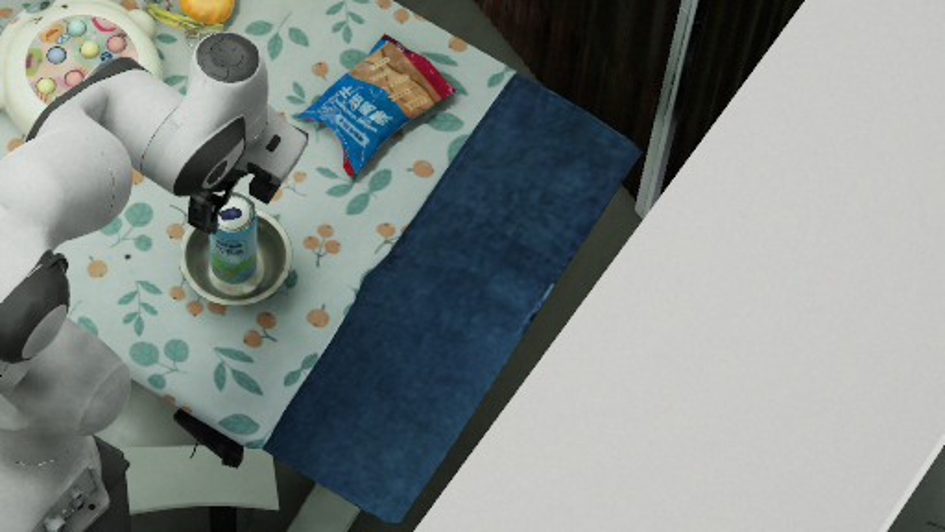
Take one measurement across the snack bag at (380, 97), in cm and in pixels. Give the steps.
Actual span: about 15.2 cm
Endpoints: (338, 136), (425, 57)
Apparent span = sqrt((425 - 338)^2 + (136 - 57)^2) = 118 px
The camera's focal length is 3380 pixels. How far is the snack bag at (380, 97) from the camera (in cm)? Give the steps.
Distance from the camera = focal length * actual span / apparent span = 3380 * 15.2 / 118 = 435.4 cm
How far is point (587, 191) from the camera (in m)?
4.184
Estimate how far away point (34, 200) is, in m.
3.340
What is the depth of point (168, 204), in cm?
414.2
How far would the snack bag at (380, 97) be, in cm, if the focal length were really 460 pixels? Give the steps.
Distance from the camera = focal length * actual span / apparent span = 460 * 15.2 / 118 = 59.3 cm
